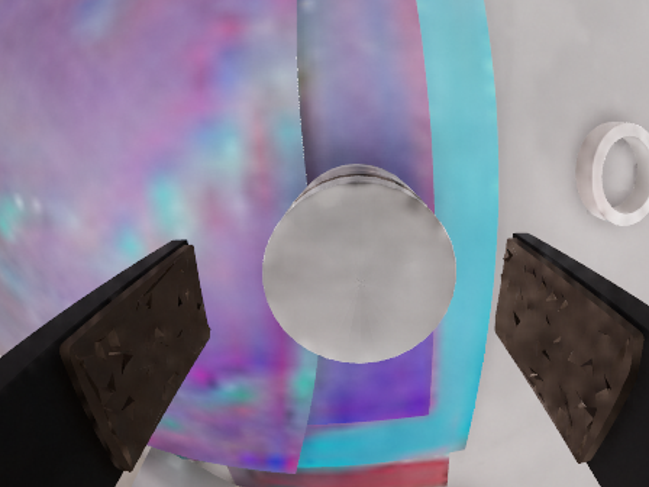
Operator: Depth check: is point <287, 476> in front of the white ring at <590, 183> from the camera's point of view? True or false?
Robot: False
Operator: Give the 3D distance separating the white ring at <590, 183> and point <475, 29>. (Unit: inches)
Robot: 3.1 in
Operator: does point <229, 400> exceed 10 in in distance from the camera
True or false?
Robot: False
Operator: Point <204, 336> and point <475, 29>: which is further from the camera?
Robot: Point <475, 29>
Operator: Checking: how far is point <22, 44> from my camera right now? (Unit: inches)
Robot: 4.7 in
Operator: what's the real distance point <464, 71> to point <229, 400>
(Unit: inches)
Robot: 7.2 in
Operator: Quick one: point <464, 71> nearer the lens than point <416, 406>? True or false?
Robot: True
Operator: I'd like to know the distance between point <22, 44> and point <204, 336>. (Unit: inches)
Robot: 7.1 in
